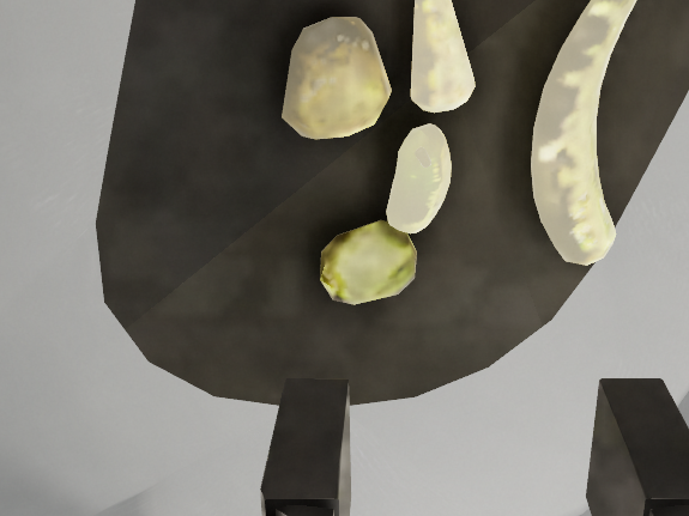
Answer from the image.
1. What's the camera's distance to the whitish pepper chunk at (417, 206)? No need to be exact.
8 inches
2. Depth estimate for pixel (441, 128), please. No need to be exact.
9 inches
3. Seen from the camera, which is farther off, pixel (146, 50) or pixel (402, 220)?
pixel (402, 220)
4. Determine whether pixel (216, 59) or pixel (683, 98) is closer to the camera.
pixel (216, 59)
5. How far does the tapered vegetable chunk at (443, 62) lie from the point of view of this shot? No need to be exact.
7 inches
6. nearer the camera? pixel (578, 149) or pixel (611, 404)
pixel (611, 404)
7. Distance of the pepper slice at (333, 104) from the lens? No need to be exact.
7 inches
